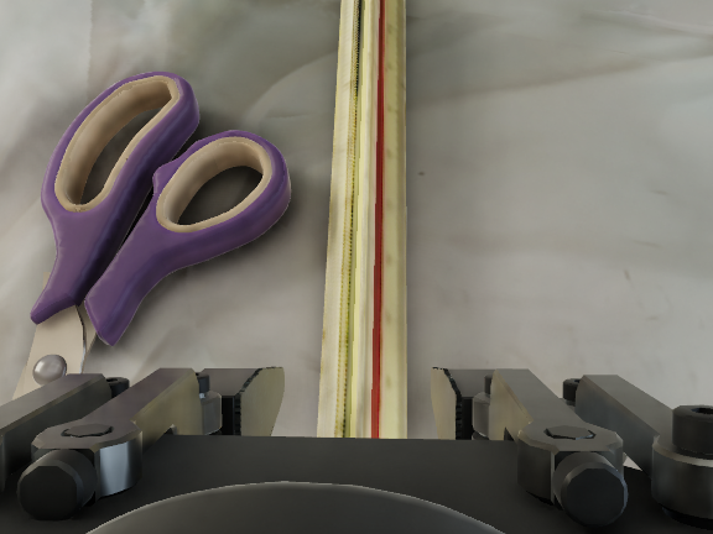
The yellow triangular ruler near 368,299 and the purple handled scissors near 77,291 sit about 3 inches from each other.
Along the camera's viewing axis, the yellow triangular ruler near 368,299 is 8 inches out.
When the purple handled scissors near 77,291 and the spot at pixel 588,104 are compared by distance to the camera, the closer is the purple handled scissors near 77,291.
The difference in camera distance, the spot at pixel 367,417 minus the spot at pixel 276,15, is -4 inches.
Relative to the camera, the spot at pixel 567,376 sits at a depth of 8 inches.
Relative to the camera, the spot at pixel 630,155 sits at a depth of 9 inches.
